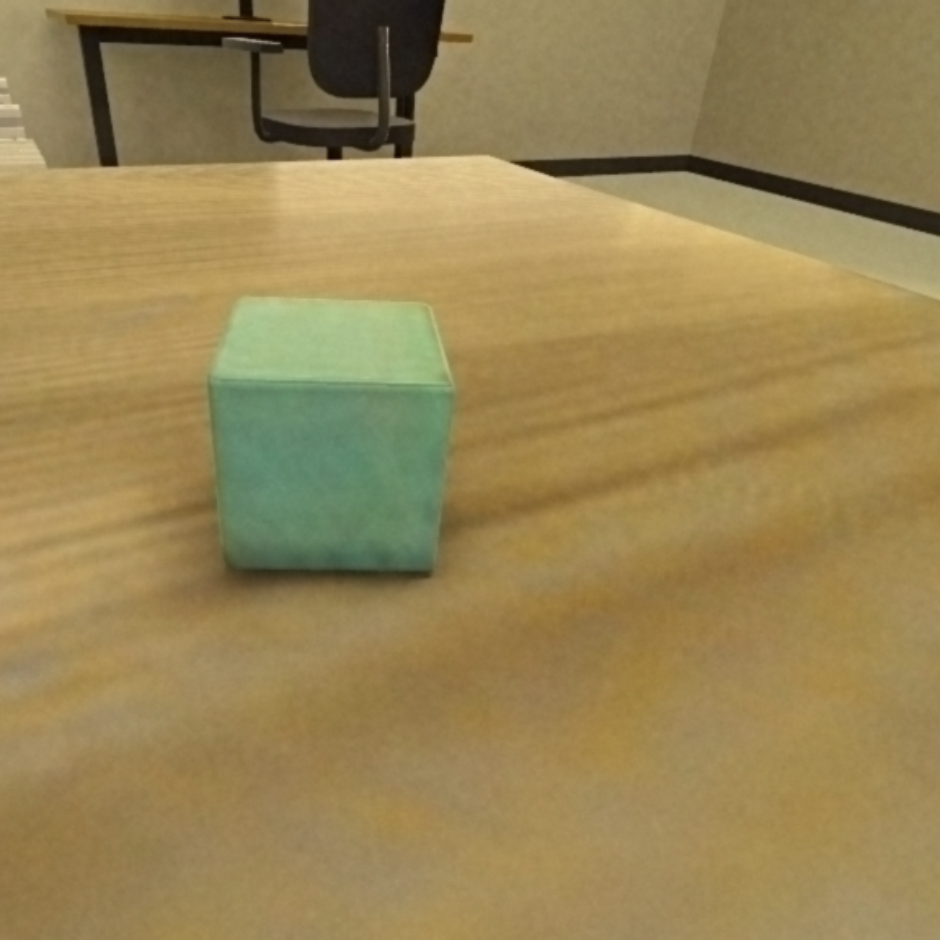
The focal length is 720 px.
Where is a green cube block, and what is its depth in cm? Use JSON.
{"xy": [351, 387], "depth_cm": 8.6}
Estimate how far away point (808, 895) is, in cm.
6.7
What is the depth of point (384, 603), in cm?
9.8
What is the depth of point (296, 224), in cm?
26.5
